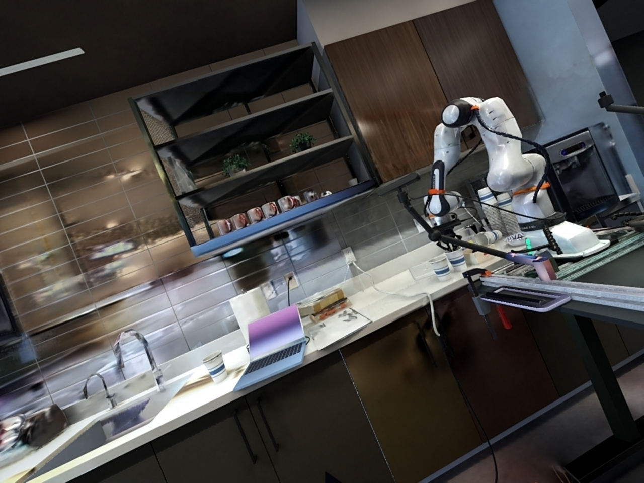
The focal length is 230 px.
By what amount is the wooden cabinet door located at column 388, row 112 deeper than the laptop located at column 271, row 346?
0.24m.
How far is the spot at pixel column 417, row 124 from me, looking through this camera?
1.43m.
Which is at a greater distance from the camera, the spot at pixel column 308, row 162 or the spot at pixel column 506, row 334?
The spot at pixel column 308, row 162.
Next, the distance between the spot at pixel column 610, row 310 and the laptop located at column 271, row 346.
1.18m.
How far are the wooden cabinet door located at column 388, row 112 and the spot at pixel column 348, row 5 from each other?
0.73m.
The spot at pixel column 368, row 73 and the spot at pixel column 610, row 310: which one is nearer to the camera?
The spot at pixel column 610, row 310.
